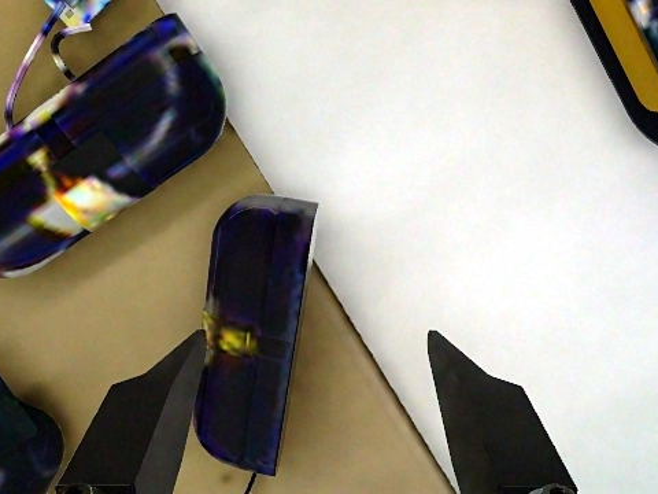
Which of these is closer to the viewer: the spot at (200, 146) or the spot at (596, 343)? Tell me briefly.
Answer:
The spot at (200, 146), I think.
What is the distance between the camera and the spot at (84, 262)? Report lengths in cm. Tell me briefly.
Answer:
Approximately 18.7 centimeters.
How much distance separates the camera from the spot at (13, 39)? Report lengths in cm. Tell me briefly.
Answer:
Maybe 16.9 centimeters.
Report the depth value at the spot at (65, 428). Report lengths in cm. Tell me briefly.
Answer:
Its depth is about 20.3 centimeters.
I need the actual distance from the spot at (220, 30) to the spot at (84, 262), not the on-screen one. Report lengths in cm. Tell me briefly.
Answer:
Estimated: 9.1 centimeters.
